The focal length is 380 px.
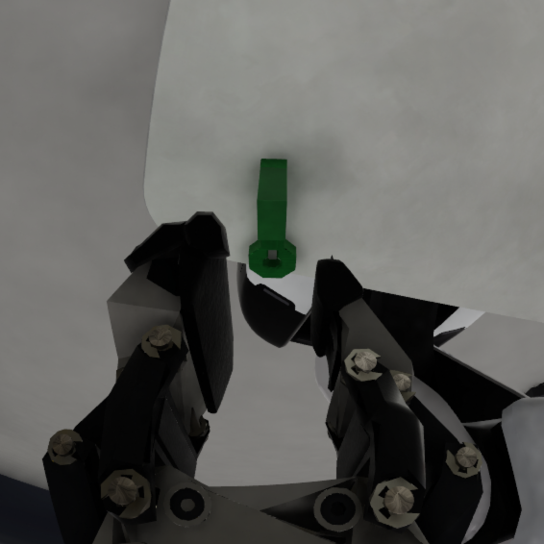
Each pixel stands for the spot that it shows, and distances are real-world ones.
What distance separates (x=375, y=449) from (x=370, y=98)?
134mm

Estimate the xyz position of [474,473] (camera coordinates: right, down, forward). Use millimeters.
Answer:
(43, 44, 66)

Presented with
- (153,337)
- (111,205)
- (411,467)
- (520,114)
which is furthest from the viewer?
(111,205)

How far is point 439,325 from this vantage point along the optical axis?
812 mm

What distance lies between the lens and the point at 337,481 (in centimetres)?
6.0

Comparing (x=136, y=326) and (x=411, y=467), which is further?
(x=136, y=326)

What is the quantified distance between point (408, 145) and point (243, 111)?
0.249ft

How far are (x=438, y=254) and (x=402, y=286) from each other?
0.035m

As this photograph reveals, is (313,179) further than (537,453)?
No

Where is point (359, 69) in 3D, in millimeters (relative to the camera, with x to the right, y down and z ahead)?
(35, -81, 134)

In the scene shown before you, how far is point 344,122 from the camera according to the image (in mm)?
153

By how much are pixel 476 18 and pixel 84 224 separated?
118.9 cm

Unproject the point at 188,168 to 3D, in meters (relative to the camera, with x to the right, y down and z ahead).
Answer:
(-0.040, -0.049, 0.173)

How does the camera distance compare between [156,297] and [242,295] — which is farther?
[242,295]

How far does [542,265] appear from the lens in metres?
0.218

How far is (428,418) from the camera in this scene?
0.082 m

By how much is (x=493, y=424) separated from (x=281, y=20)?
17.16 inches

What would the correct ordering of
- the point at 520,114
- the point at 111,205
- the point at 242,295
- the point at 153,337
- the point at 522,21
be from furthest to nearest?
the point at 111,205, the point at 242,295, the point at 520,114, the point at 522,21, the point at 153,337

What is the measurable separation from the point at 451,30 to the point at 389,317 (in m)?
0.646

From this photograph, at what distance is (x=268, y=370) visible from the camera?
1772mm

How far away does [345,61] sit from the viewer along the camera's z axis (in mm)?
132

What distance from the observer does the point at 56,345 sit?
171.8 centimetres

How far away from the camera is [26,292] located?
138.6 cm
